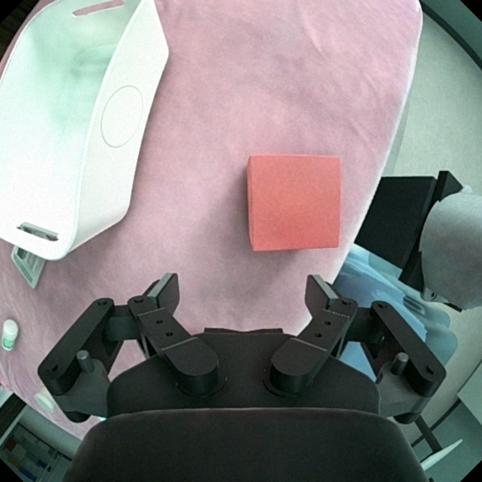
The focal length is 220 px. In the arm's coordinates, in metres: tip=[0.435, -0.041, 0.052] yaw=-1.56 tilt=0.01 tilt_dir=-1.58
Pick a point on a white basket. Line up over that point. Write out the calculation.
White basket: at (56, 136)
Going straight down, the gripper lands at: (241, 248)
Gap right in the picture ≈ -0.244 m
Gap up in the picture ≈ 0.146 m
Picture right, in the arm's axes = (cos(yaw), sin(yaw)) = (cos(-1.56), sin(-1.56)) = (0.011, -1.000)
Picture up, in the arm's axes = (-sin(yaw), cos(yaw)) = (1.000, 0.011)
Move = gap right · picture right + gap up · picture up = -0.244 · (0.011, -1.000) + 0.146 · (1.000, 0.011) = (0.143, 0.246) m
New position = tip + move = (0.435, -0.041) + (0.143, 0.246) = (0.578, 0.205) m
Length of the move = √(0.143² + 0.246²) = 0.285 m
Lined up to begin with (within 0.02 m)? 0.285 ≥ 0.02, so no
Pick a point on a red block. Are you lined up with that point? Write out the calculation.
Red block: at (298, 213)
Going straight down, the gripper lands at: (241, 248)
Gap right in the picture ≈ 0.041 m
Gap up in the picture ≈ 0.046 m
Picture right, in the arm's axes = (cos(yaw), sin(yaw)) = (cos(-1.56), sin(-1.56)) = (0.011, -1.000)
Picture up, in the arm's axes = (-sin(yaw), cos(yaw)) = (1.000, 0.011)
Move = gap right · picture right + gap up · picture up = 0.041 · (0.011, -1.000) + 0.046 · (1.000, 0.011) = (0.046, -0.040) m
New position = tip + move = (0.435, -0.041) + (0.046, -0.040) = (0.481, -0.081) m
Length of the move = √(0.046² + (-0.040)²) = 0.061 m
Lined up (within 0.02 m)? 0.061 ≥ 0.02, so no
